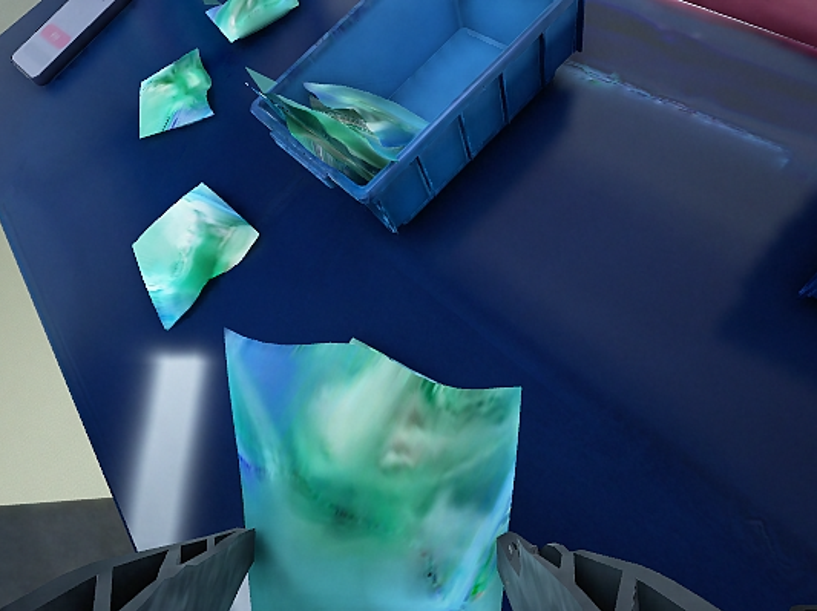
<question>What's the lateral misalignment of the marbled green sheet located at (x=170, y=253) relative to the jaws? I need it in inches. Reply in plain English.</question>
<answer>The left/right gap between the gripper fingers and the marbled green sheet located at (x=170, y=253) measures 5.0 inches left.</answer>
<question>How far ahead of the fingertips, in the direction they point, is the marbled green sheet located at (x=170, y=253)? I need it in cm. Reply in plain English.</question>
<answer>Measured along the approach axis, the fingertips are short of the marbled green sheet located at (x=170, y=253) by 13.9 centimetres.</answer>
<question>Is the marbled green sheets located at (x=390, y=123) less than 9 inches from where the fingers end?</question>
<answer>Yes.</answer>
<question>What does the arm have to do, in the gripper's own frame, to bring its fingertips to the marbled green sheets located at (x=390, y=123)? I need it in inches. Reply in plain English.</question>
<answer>In gripper coordinates, the offset from the fingertips to the marbled green sheets located at (x=390, y=123) is 0.1 inches right, 5.8 inches up and 3.0 inches forward.</answer>
